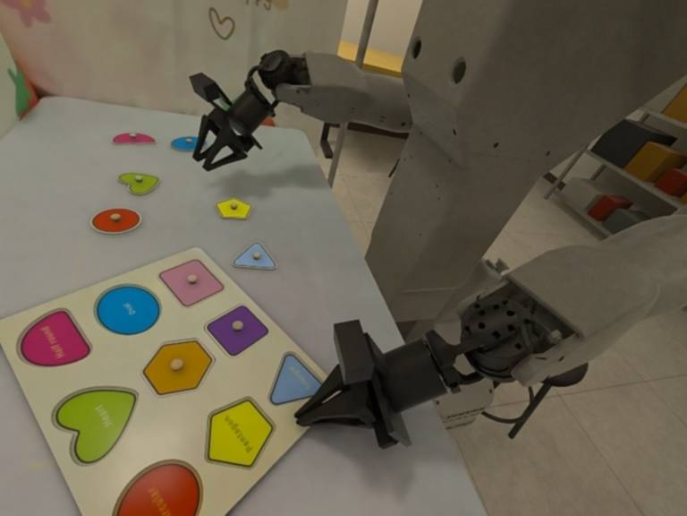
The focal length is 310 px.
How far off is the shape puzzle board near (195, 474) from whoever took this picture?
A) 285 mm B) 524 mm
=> A
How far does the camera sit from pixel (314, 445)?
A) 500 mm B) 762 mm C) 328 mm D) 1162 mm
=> C
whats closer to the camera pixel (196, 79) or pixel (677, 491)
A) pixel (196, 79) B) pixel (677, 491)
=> A
